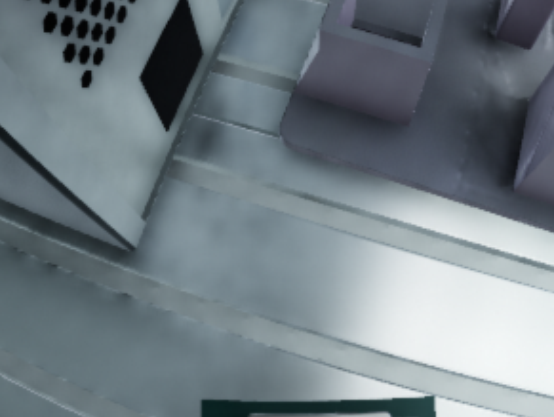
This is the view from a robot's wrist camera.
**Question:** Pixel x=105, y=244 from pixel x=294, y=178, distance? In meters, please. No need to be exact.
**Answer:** Somewhere around 0.06 m.

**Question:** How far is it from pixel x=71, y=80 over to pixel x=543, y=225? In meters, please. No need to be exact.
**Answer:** Just about 0.14 m.

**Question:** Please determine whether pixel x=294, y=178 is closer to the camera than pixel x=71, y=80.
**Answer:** no

